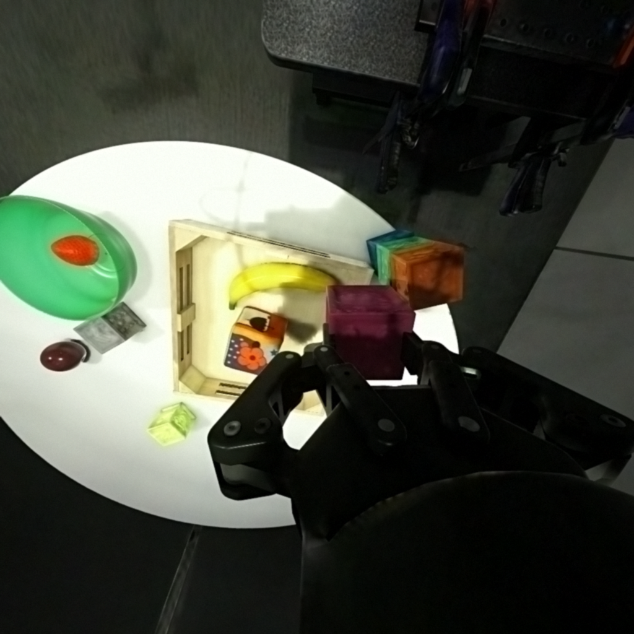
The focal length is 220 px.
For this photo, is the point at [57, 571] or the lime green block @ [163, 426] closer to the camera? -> The lime green block @ [163, 426].
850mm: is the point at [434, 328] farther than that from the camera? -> No.
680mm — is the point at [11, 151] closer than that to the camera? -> No.
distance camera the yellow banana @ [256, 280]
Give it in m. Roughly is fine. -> 0.34m.
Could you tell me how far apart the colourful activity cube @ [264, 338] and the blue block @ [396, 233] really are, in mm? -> 257mm.
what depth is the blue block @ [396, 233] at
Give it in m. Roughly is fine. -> 0.34m.
